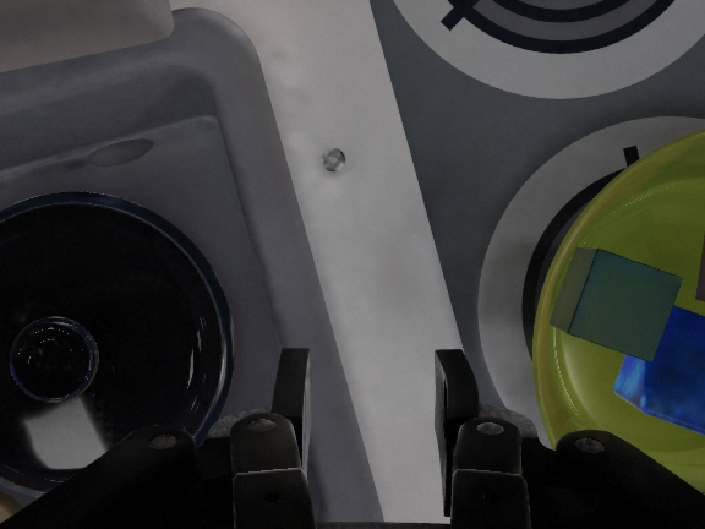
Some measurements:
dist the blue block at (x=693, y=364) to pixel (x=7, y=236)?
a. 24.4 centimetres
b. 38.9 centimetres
a. 24.4 centimetres
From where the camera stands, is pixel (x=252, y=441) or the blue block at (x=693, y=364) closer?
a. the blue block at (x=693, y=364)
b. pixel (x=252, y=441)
b. pixel (x=252, y=441)
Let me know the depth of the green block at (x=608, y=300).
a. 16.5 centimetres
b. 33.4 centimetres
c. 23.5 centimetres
c. 23.5 centimetres
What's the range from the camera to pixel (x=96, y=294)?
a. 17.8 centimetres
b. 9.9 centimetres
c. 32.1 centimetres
c. 32.1 centimetres
